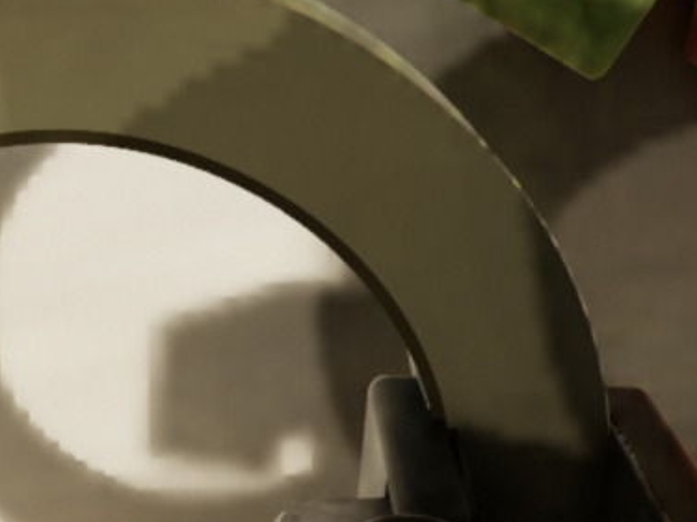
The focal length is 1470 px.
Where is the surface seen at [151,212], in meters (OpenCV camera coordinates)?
(-0.035, -0.009, 0.264)

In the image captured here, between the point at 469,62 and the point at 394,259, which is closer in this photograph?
the point at 394,259

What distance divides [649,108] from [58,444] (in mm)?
125

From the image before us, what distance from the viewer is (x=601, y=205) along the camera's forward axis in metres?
0.272

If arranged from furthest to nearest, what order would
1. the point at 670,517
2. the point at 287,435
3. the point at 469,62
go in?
the point at 287,435 → the point at 469,62 → the point at 670,517

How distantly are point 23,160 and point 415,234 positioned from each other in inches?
5.04

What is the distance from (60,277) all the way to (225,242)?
0.102 ft

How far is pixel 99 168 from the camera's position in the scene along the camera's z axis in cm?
26.0

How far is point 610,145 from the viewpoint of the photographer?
10.56 inches

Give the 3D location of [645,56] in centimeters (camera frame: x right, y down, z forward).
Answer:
(5.1, -3.5, 26.3)

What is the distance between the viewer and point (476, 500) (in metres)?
0.159

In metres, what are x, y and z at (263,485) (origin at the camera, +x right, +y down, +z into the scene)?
(-0.017, 0.044, 0.284)

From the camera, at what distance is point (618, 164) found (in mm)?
269

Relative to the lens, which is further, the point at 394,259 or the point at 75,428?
the point at 75,428

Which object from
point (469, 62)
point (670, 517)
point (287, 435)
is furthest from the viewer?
point (287, 435)

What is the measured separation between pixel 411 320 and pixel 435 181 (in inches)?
0.58

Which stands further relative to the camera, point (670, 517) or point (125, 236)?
point (125, 236)

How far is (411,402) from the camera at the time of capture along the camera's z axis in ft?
0.521

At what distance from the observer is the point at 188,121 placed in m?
0.143

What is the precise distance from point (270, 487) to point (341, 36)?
0.518 ft

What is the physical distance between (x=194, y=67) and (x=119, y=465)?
0.153 metres

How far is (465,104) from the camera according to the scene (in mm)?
263

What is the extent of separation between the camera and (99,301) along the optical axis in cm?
26.8
